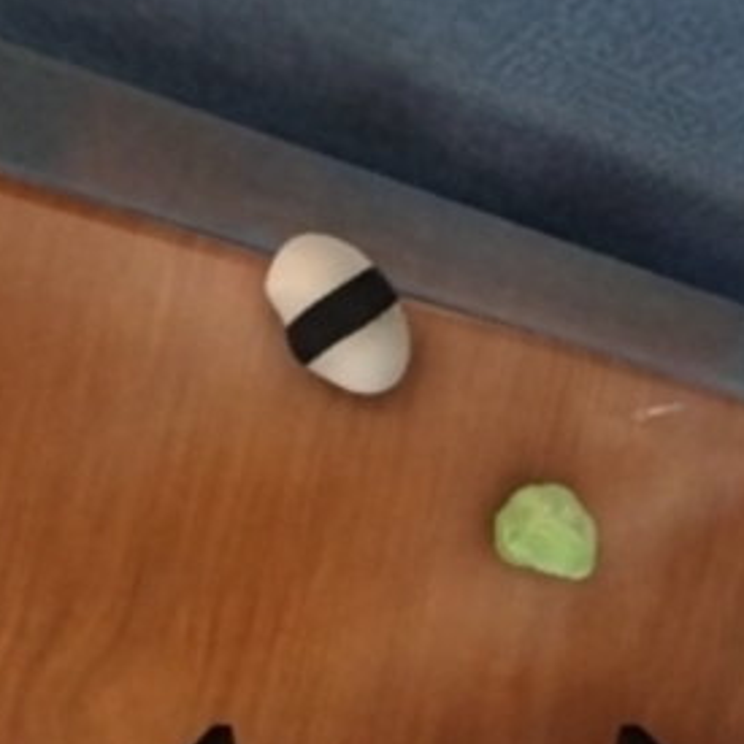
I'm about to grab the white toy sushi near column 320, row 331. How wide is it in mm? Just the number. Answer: 36
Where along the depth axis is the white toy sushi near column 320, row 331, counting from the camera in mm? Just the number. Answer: 142
